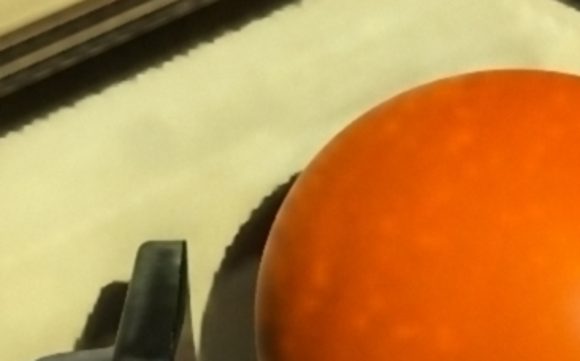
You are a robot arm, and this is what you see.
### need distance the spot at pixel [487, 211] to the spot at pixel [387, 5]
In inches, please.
Approximately 3.1 inches

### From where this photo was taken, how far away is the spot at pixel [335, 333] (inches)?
Approximately 5.3 inches

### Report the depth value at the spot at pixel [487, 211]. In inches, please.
Approximately 5.0 inches

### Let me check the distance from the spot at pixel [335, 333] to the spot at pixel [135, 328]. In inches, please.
Approximately 0.9 inches

